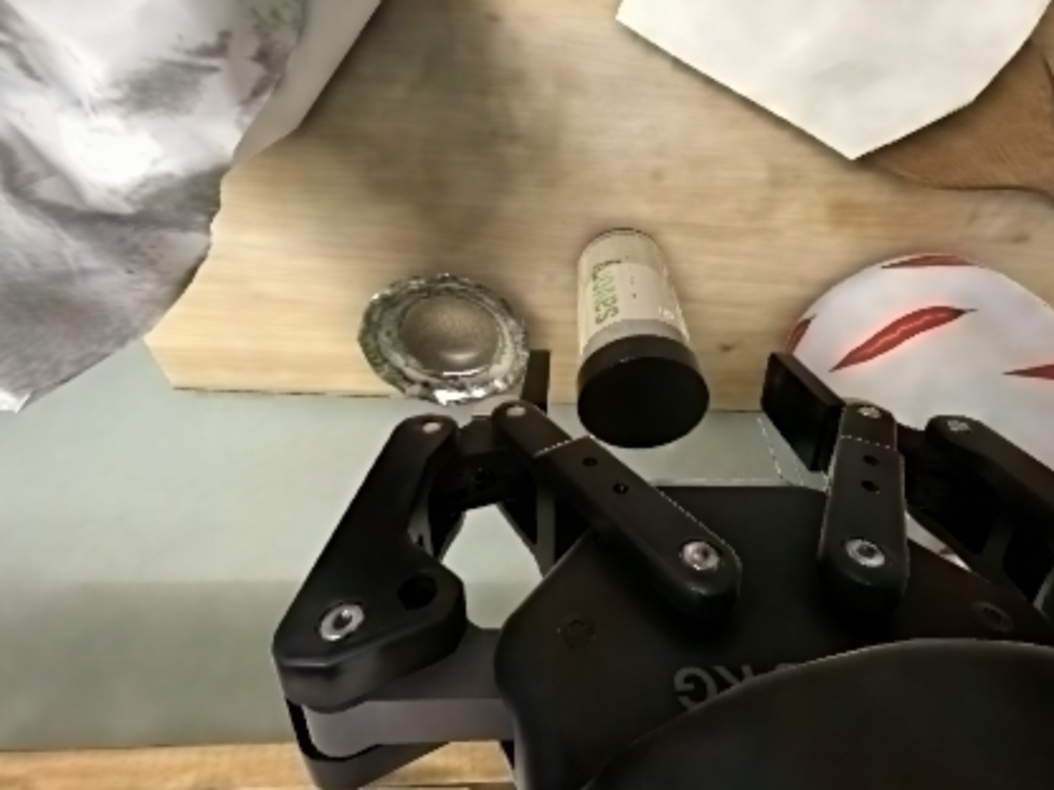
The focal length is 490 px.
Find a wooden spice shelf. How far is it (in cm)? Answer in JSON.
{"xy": [252, 763], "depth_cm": 13.5}
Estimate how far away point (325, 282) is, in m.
0.27
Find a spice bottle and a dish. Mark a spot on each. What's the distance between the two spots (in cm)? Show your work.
Spice bottle: pixel (642, 284), depth ≈ 21.0 cm
Dish: pixel (416, 353), depth ≈ 28.7 cm
Gap across the image ≈ 12.8 cm
Depth gap = 28.7 − 21.0 = 7.7 cm
Total distance = √(gap across the image² + depth gap²) = √(12.8² + 7.7²) = 14.9 cm
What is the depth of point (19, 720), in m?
0.19
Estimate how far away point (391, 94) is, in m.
0.21
